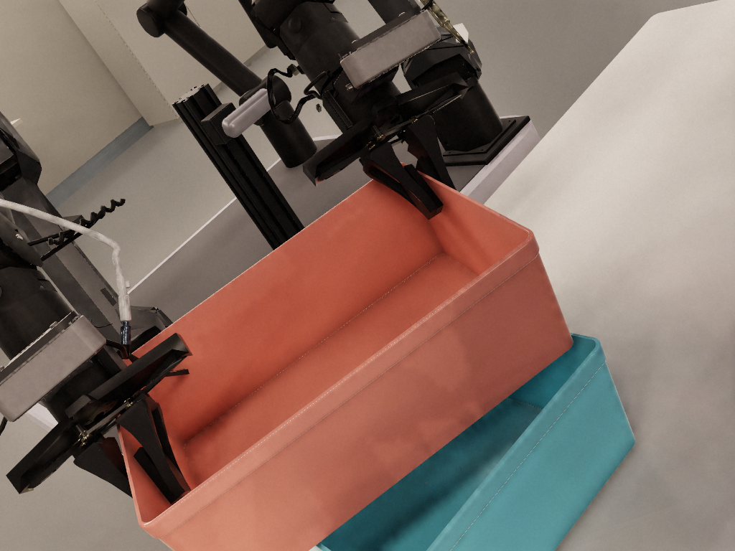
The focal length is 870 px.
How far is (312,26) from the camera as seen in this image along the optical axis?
746mm

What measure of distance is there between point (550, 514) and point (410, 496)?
162mm

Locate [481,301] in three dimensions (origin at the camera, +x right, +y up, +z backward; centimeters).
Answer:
(7.6, -1.7, -58.1)

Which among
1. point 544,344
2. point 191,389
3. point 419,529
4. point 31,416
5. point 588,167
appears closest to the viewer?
point 544,344

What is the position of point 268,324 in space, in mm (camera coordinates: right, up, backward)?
(-89, -44, -784)

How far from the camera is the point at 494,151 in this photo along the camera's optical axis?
123.8 cm

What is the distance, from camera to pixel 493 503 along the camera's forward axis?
0.584 m

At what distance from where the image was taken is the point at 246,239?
4.891 ft

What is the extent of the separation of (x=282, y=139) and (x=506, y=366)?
1103 mm

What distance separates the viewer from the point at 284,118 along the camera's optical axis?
5.319 feet

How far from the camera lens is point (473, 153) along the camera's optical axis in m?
1.261

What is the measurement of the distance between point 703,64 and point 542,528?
0.734 meters

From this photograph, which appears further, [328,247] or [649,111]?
[649,111]

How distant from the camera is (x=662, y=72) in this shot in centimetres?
115.9

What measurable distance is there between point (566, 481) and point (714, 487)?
10.0 cm

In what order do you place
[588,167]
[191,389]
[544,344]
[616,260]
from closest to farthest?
[544,344] → [191,389] → [616,260] → [588,167]

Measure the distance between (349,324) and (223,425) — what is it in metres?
0.145

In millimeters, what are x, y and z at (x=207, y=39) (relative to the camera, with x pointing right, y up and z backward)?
(-299, 442, -1633)

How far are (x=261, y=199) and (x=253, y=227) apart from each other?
0.391 metres

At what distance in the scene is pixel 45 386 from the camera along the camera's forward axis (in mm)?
568

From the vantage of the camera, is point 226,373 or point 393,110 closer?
point 393,110

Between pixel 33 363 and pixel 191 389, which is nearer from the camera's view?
pixel 33 363

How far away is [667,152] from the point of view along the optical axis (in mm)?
990
